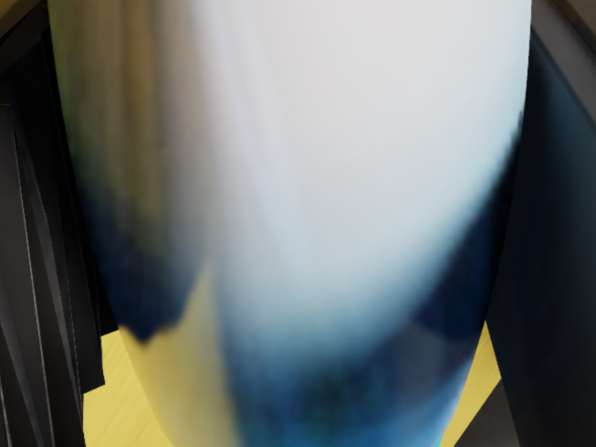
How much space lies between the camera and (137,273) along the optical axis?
5.1cm

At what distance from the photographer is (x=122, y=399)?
403mm

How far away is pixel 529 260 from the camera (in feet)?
0.21

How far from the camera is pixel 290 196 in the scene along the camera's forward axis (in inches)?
1.45

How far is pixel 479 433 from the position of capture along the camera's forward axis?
3.012 feet

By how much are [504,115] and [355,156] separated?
0.02 metres

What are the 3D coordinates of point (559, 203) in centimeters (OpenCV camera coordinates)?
(1.6, -0.1, 5.7)

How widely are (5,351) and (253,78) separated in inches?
1.18

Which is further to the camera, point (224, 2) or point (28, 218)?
point (28, 218)

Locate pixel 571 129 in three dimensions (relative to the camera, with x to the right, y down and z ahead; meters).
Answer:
(0.016, -0.005, 0.054)

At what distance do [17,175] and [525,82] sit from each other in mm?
29

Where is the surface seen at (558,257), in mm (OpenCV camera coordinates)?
(16, 2, 57)

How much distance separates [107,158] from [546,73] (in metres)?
0.03

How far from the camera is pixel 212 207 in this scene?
0.04m

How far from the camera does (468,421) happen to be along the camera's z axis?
0.68 metres

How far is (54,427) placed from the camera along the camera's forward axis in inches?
2.58

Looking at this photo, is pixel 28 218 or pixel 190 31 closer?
pixel 190 31

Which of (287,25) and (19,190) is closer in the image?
(287,25)

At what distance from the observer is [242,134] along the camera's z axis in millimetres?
32
